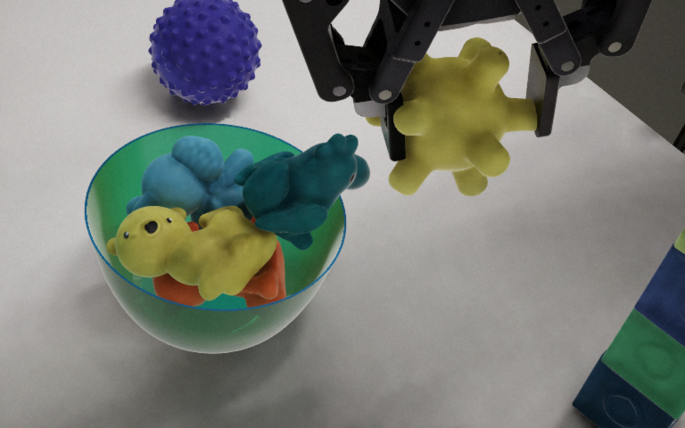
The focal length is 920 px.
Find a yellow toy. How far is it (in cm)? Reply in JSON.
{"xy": [453, 129], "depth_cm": 37.5}
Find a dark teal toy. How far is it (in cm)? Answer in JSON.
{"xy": [321, 174], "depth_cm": 53.3}
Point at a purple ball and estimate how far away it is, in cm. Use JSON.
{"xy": [184, 37], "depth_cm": 66.8}
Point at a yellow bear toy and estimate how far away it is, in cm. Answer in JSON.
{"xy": [189, 260], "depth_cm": 52.5}
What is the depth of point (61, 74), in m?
0.725
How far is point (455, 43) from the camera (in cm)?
84.9
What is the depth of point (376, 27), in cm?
36.1
